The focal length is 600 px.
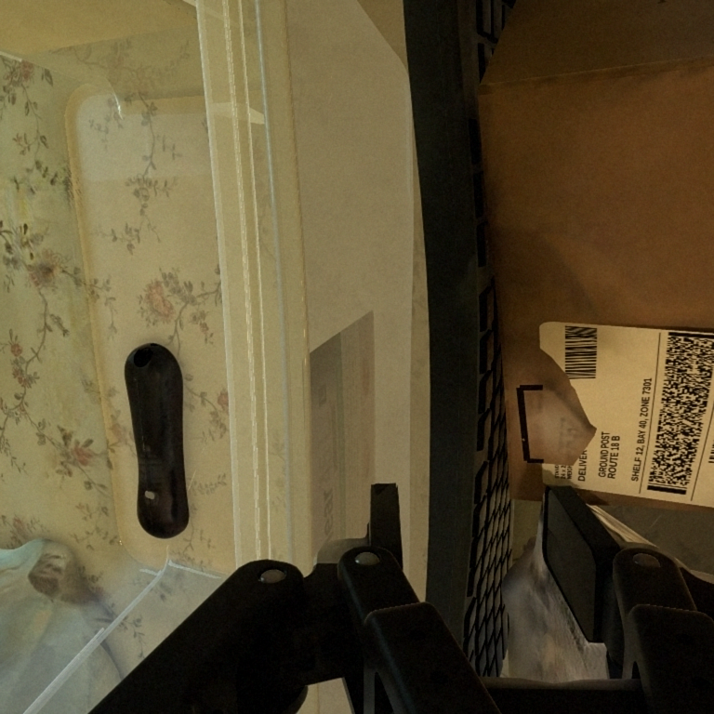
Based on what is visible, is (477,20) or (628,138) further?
(477,20)

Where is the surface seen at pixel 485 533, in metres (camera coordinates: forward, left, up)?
(0.307, -0.066, -0.090)

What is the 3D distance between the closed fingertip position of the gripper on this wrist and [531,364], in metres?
0.127

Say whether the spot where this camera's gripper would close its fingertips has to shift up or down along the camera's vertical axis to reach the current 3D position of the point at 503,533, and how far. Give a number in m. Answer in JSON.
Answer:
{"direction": "down", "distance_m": 0.066}

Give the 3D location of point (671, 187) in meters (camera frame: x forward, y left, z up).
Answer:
(0.213, -0.112, 0.060)

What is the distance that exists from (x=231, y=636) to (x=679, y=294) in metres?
0.215

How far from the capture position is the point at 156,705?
0.081 metres

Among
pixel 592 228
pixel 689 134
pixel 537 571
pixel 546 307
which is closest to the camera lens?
pixel 689 134

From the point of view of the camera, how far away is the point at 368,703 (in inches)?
3.79

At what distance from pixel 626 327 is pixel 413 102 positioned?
12.5cm

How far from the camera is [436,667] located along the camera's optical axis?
0.082 meters

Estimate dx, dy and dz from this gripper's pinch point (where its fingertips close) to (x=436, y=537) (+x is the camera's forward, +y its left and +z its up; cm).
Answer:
(12.1, -0.7, -4.3)

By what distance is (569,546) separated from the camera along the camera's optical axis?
0.143 m

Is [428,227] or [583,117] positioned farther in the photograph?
[428,227]

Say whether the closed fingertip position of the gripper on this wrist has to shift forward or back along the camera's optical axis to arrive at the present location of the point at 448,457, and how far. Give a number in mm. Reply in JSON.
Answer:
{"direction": "forward", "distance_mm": 100}

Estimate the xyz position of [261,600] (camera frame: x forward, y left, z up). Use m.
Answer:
(0.105, 0.017, -0.042)

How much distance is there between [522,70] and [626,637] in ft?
0.607

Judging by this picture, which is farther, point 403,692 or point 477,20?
point 477,20

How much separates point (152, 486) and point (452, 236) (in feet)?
1.431

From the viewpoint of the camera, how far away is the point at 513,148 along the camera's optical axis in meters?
0.221

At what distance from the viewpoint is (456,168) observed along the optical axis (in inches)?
8.72

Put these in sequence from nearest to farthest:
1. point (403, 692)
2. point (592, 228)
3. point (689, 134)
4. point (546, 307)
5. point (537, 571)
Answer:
point (403, 692) → point (689, 134) → point (592, 228) → point (546, 307) → point (537, 571)

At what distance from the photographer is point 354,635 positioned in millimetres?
114

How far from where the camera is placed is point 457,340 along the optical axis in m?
0.243

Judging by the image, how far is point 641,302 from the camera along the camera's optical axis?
24.3 cm

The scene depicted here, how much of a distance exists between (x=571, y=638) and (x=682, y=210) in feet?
0.593
